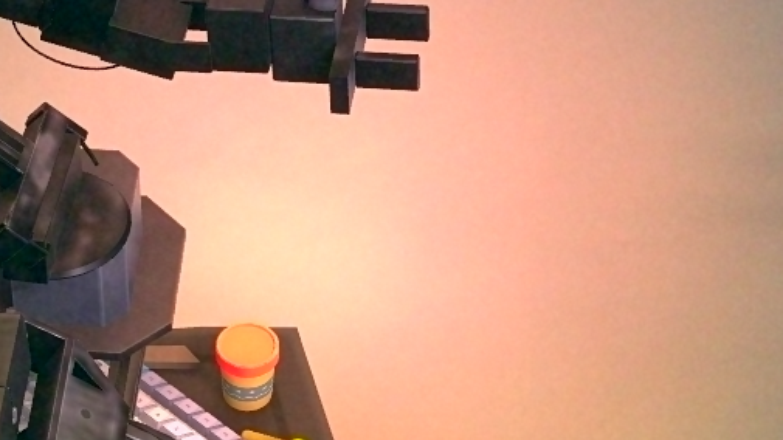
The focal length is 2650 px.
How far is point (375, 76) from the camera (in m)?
1.554
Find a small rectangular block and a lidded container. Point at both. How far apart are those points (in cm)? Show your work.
Small rectangular block: pixel (174, 360), depth ≈ 194.5 cm
Lidded container: pixel (245, 357), depth ≈ 188.9 cm
Offset in the image plane ≈ 5.3 cm
Depth offset = 194.5 − 188.9 = 5.6 cm
Total distance = √(offset in the image plane² + depth offset²) = √(5.3² + 5.6²) = 7.7 cm
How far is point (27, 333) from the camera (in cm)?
118.4
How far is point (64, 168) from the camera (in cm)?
170.4
